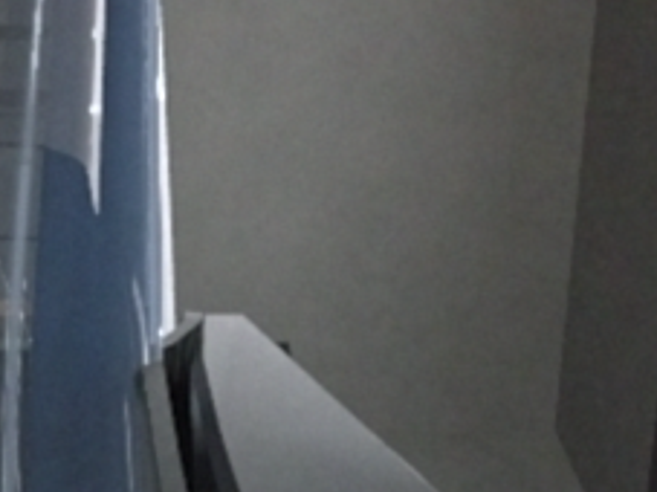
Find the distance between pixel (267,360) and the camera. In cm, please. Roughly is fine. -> It's roughly 7 cm from the lens.
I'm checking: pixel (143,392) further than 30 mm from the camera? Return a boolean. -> true
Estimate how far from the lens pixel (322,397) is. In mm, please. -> About 61 mm from the camera.
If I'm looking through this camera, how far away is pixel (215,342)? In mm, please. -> It's roughly 72 mm from the lens.
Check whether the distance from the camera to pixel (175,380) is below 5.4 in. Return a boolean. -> true
